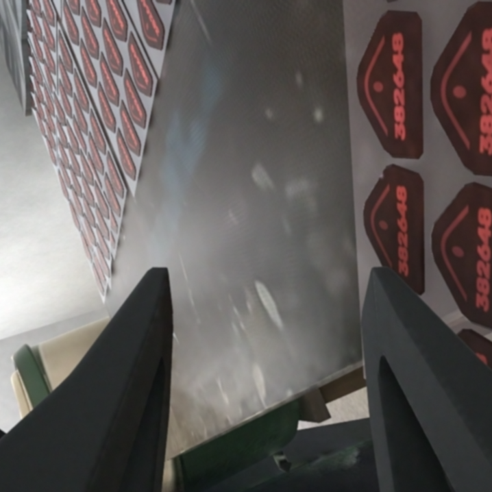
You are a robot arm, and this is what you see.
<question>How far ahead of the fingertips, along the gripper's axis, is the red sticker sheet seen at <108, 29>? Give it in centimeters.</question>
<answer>Around 29.2 cm</answer>
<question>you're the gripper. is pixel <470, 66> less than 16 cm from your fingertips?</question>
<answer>Yes</answer>
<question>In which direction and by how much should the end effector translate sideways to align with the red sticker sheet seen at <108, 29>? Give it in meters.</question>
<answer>Left by 0.084 m</answer>
